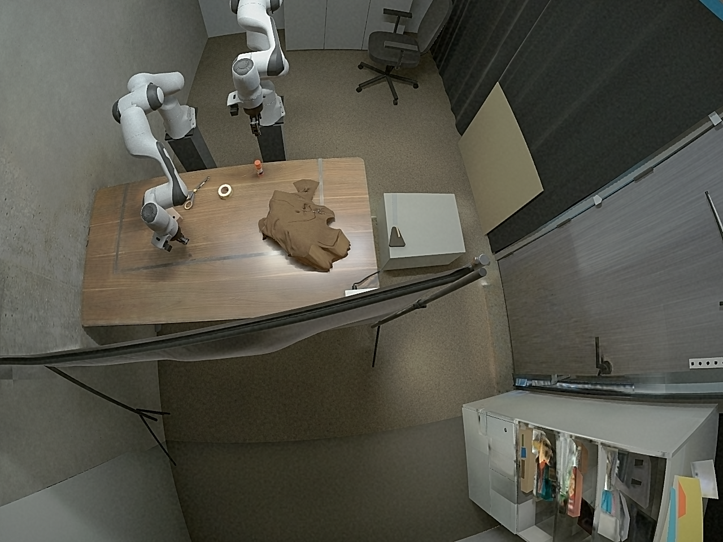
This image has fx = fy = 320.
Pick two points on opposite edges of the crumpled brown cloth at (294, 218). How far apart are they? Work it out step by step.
True size: about 38.8 cm
Edges: (280, 190), (321, 269)
Apparent size = sqrt((321 - 280)^2 + (269 - 190)^2) = 89 px
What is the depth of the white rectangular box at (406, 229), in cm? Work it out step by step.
True size: about 58.8 cm
Edges: (377, 232), (460, 224)
Apparent size = sqrt((460 - 377)^2 + (232 - 224)^2) = 83 px
Distance = focal length * true size / apparent size = 320 * 58.8 / 83 = 226.7 cm
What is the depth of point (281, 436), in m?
1.91
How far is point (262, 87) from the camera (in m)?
1.26
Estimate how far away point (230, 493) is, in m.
1.75
